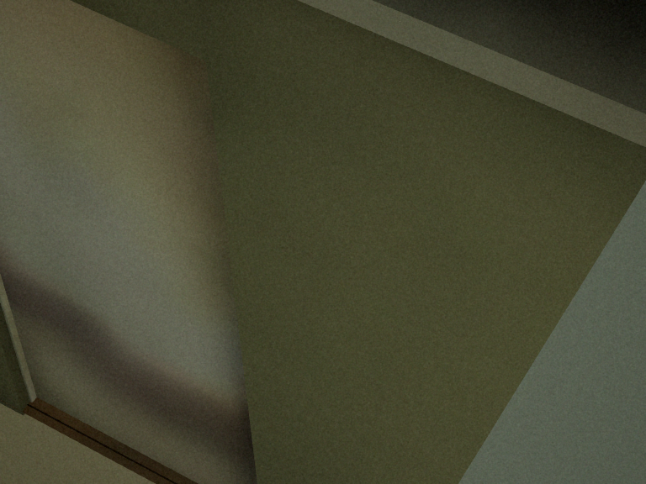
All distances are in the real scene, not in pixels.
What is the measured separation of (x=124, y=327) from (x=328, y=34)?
1.76 metres

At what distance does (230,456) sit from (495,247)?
180.6cm

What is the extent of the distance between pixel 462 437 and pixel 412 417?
0.428 ft

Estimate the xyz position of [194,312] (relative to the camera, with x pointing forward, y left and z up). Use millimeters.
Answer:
(4735, 318, -174)

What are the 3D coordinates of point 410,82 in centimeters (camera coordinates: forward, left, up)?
(343.0, -15.8, 28.6)

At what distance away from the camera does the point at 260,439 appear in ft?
16.16

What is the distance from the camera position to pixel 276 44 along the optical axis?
3.57 m

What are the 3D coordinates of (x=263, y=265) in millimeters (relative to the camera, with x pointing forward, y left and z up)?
(4229, 131, -51)

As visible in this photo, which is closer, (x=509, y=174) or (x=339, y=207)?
(x=509, y=174)

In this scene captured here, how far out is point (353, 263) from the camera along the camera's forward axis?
4.01 meters

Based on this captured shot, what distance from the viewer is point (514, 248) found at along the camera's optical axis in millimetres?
3643

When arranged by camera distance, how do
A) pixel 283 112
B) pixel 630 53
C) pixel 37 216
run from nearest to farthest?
pixel 630 53 → pixel 283 112 → pixel 37 216

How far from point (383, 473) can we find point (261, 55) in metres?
1.43

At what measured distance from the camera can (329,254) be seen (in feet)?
13.25

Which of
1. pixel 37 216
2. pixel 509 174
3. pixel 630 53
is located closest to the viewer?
pixel 630 53

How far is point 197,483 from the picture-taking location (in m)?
5.55

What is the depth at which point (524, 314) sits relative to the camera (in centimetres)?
379.8

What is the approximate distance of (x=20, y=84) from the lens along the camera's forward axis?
4.36m

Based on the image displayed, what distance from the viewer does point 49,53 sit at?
4181mm

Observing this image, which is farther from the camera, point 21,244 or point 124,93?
point 21,244

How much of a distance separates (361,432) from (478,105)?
140.8 centimetres

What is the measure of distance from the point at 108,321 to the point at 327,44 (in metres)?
1.77
